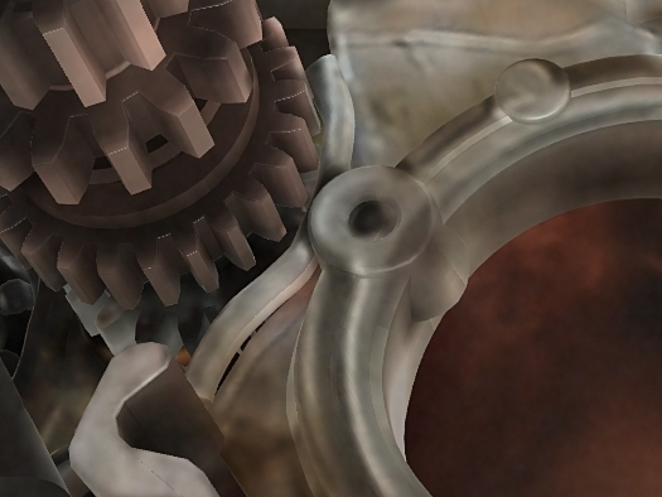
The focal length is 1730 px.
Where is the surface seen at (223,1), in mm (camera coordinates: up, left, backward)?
(28, 12, -195)

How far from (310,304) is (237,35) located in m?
0.03

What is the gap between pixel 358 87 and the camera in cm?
23.2

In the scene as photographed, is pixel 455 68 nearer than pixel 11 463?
No

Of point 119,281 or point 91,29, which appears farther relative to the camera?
point 119,281

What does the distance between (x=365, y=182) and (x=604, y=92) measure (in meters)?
0.03

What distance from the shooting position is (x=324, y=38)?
0.25 meters

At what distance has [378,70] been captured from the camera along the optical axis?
0.764 feet

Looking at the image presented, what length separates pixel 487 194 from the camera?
0.22m

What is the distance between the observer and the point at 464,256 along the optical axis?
0.22 meters

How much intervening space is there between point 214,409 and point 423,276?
3.0 cm

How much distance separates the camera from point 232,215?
0.21m

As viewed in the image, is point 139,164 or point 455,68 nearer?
point 139,164

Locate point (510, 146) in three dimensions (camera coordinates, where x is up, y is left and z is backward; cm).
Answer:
(1.3, -2.2, -21.6)

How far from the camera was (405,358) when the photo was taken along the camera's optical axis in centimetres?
21.7

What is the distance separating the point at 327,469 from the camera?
0.656ft

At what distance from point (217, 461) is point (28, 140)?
45 millimetres

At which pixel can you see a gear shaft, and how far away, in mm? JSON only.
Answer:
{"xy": [134, 134], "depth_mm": 191}
